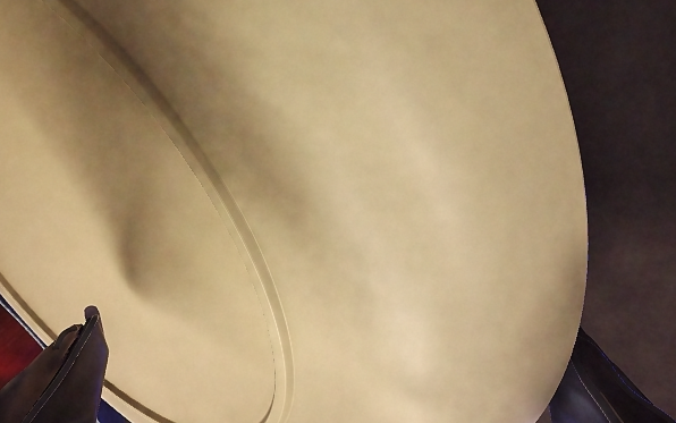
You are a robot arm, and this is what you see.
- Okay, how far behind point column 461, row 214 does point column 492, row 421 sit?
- Estimated 0.022 m.
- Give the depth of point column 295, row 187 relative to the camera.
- The depth is 0.079 m.
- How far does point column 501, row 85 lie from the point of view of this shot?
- The depth is 0.074 m.
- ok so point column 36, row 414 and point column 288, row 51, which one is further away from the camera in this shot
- Point column 36, row 414 is more distant.
